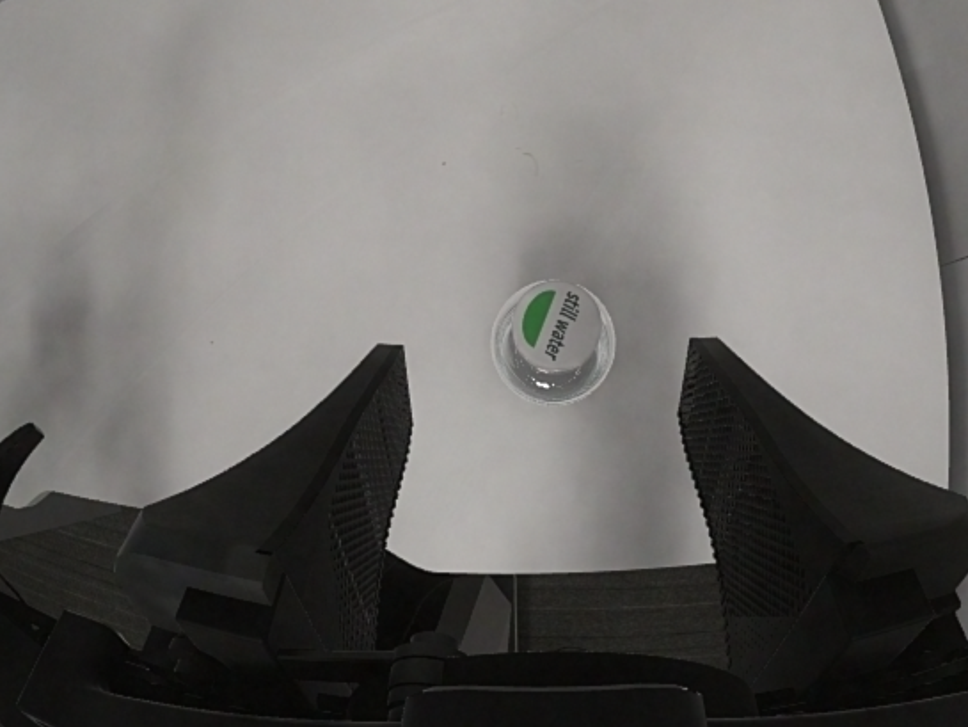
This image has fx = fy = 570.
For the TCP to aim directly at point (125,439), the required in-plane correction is 33.0 cm to the left and 19.3 cm down.
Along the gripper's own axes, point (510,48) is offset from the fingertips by 2.3 cm to the left, 4.9 cm up and 34.7 cm forward.
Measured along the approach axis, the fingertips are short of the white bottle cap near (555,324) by 6.6 cm.
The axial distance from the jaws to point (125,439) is 16.8 cm.
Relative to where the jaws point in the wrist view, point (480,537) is 23.0 cm down.
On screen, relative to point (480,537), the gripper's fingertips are higher.
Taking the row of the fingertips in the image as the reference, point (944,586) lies below it.
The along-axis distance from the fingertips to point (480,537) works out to 13.7 cm.
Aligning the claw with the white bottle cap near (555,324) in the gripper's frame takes 0.4 cm to the right and 2.5 cm down.
